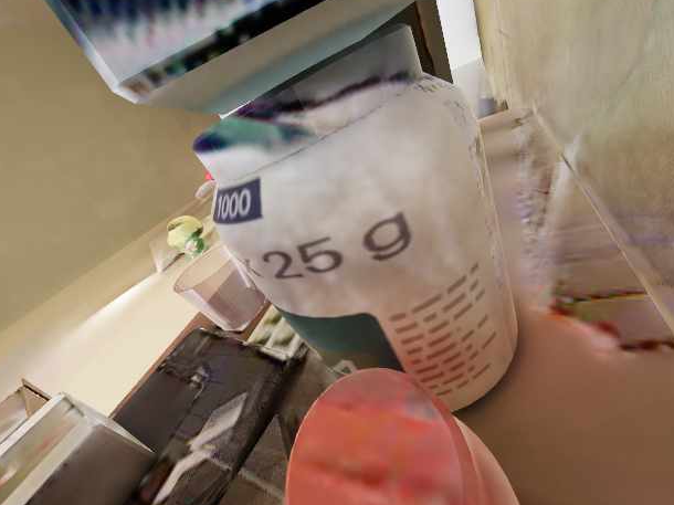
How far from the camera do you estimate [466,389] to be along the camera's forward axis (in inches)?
4.97

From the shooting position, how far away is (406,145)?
69mm

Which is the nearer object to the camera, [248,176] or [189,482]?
[248,176]

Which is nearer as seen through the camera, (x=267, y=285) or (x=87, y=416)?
(x=267, y=285)

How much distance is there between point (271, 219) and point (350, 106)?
0.04 m

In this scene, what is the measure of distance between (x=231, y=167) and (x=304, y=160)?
28 millimetres

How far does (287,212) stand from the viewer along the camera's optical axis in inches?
2.89

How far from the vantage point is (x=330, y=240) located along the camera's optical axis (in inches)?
2.96

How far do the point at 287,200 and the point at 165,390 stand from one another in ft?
0.79

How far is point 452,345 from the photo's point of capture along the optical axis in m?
0.11

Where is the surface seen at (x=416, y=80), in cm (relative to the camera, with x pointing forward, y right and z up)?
(8.2, 2.6, 5.8)

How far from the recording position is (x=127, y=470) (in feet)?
0.54

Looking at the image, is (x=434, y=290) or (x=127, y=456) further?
(x=127, y=456)

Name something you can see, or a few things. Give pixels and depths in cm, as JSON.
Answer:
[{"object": "open white box", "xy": [70, 470], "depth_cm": 14.2}, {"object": "white tub", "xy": [406, 186], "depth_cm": 7.1}]

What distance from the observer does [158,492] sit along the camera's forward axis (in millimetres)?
157

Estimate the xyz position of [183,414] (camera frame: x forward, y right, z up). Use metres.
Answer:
(0.193, -0.113, -0.117)

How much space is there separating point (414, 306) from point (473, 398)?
0.07 meters

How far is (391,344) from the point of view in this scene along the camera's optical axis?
10.3 cm
